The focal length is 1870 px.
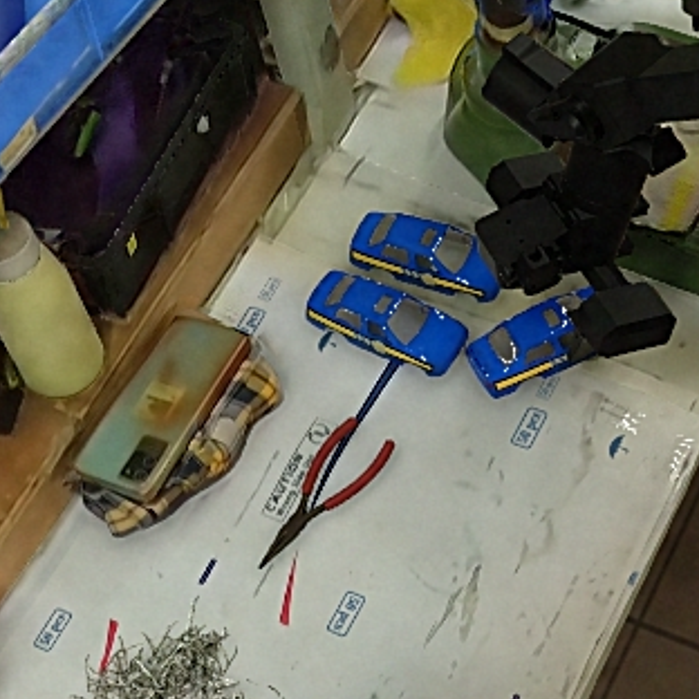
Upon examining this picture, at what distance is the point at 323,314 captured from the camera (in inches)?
59.07

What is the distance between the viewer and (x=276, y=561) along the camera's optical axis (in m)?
1.408

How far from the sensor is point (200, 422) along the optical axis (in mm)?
1429

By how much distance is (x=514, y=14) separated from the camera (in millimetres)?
1474

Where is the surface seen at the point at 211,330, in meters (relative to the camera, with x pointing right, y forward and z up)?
(-0.109, 1.474, 0.015)

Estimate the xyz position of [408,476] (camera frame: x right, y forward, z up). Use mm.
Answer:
(45, 1429, -95)

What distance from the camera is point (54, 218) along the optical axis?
144.7 cm

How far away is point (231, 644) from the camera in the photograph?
137.5 centimetres

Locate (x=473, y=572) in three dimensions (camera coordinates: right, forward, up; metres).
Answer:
(0.090, 1.376, -0.161)

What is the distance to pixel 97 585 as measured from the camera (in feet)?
4.667

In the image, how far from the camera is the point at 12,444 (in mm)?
1436

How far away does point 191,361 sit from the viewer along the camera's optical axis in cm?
145.9
